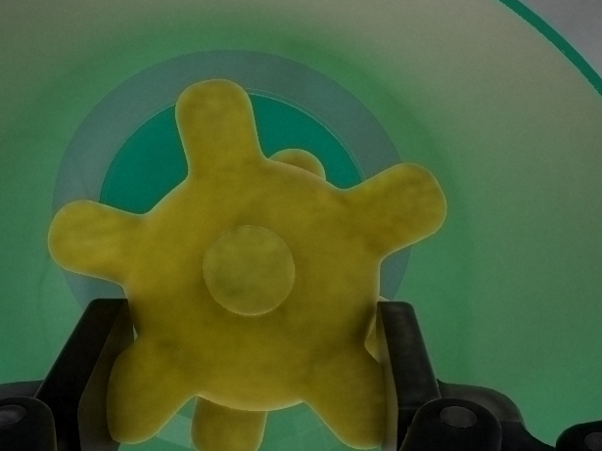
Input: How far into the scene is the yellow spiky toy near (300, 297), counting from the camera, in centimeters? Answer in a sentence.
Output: The camera is 14.0 centimeters from the yellow spiky toy near (300, 297).
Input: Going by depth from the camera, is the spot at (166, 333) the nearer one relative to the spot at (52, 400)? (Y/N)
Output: N
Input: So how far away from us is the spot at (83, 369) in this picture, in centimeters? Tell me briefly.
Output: Approximately 12.8 centimeters.
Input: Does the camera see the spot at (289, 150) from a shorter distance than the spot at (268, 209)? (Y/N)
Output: N
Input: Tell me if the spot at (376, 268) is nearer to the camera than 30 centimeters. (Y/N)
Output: Y
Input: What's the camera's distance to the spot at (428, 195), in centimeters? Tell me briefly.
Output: Estimated at 14.8 centimeters.
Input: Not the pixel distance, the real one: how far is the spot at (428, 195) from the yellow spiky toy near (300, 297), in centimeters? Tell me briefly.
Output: About 3.0 centimeters, straight-line.
